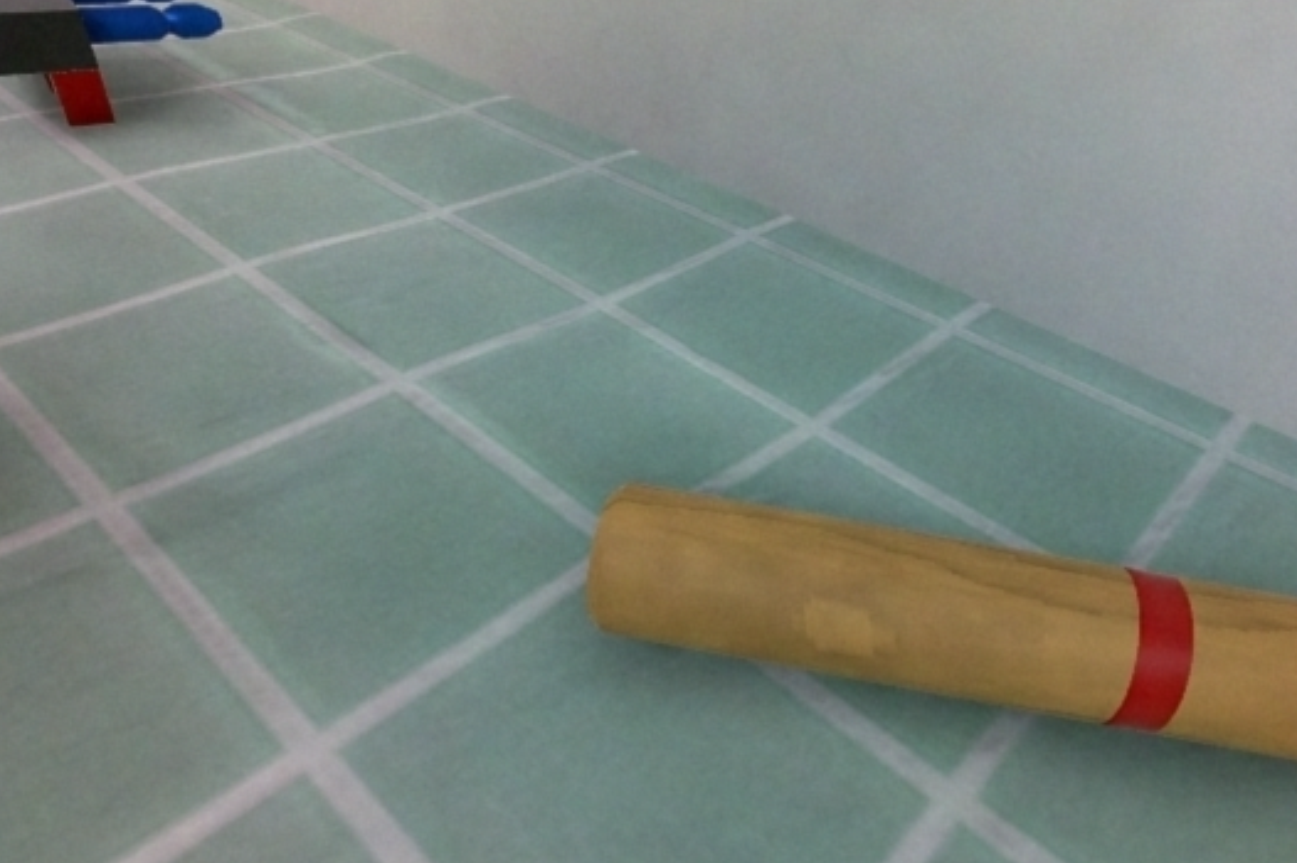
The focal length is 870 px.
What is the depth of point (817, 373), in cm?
13.9
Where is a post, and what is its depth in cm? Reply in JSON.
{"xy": [642, 578], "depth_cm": 8.3}
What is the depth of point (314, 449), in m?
0.11
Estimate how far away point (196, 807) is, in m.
0.07
